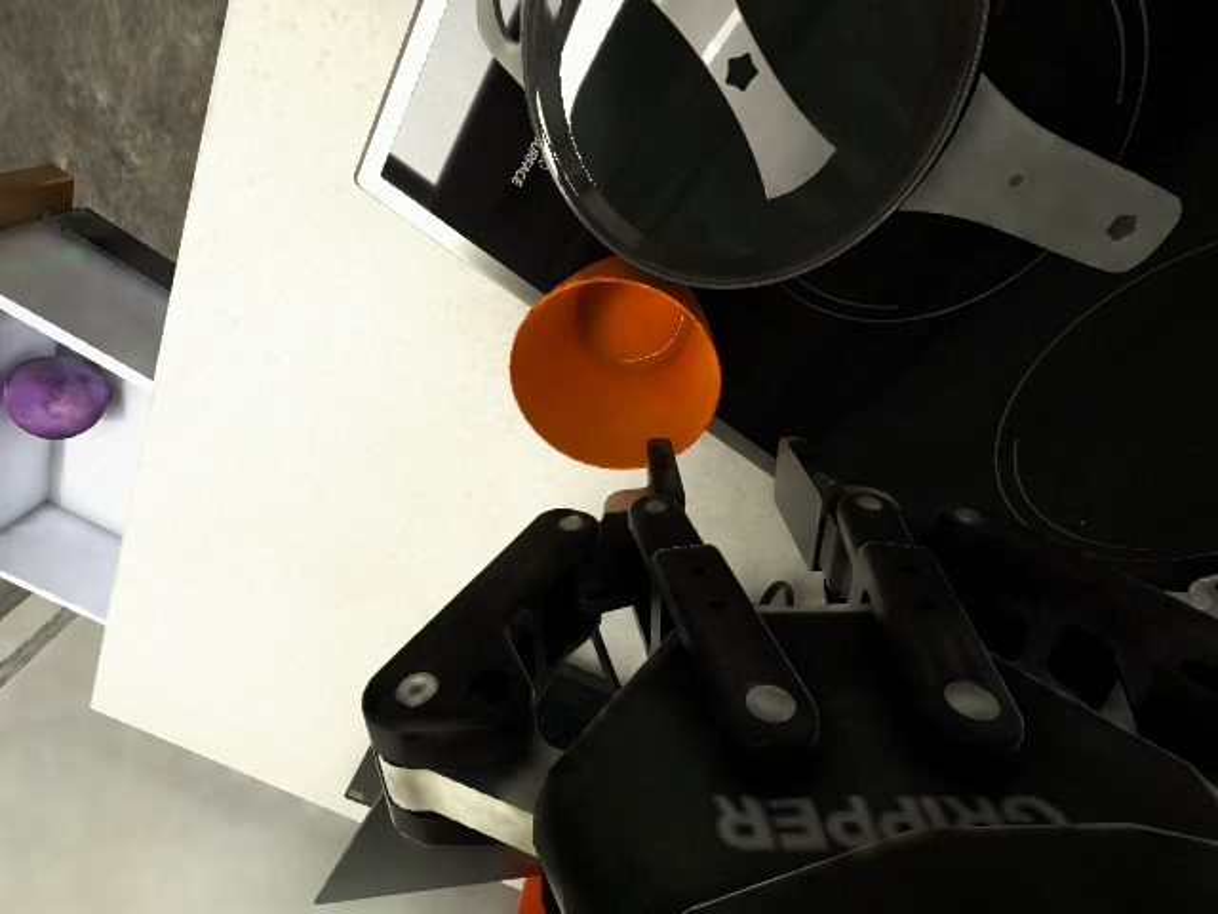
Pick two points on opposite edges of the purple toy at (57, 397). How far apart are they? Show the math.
Physical size: about 7.7 cm
Endpoints: (57, 356), (57, 439)
Size in the image = 439 - 356 = 83 px
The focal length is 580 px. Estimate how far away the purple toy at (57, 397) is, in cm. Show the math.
Distance = focal length * physical size / size in the image = 580 * 7.7 / 83 = 53.8 cm
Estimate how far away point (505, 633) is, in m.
0.091
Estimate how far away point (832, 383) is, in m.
0.283
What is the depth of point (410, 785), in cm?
8.1
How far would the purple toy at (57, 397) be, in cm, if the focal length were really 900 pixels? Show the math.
Distance = focal length * physical size / size in the image = 900 * 7.7 / 83 = 83.5 cm
